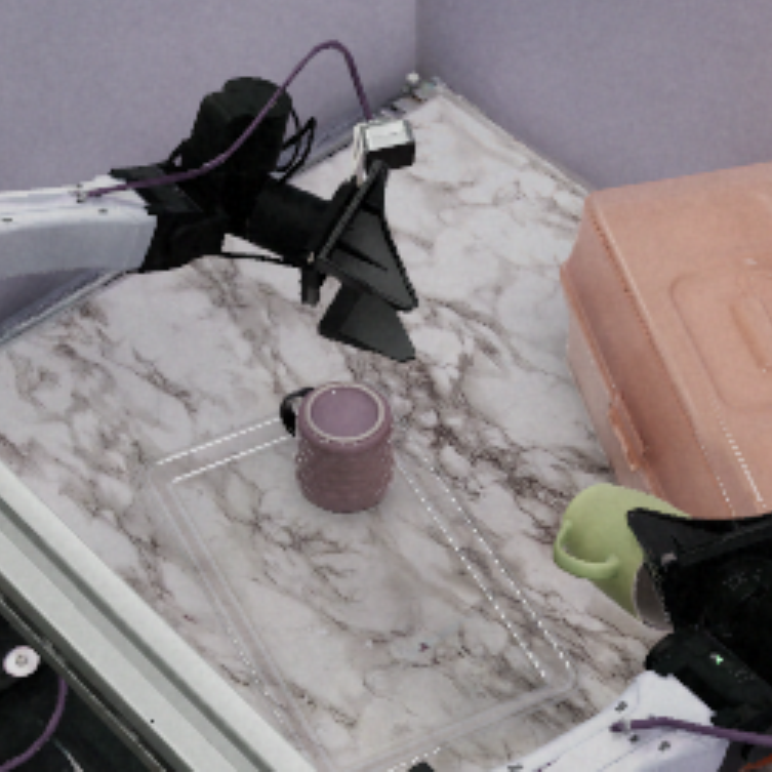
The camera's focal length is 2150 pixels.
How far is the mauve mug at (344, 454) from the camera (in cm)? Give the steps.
Real span ~ 11.9 cm
Opposite edges: (329, 381), (356, 513)
Span in the image = sqrt((356 - 329)**2 + (513 - 381)**2) = 135 px
Depth = focal length * real span / span in the image = 2150 * 11.9 / 135 = 189.5 cm
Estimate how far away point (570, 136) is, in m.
2.197
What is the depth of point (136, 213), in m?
1.646
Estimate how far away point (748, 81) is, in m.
1.943
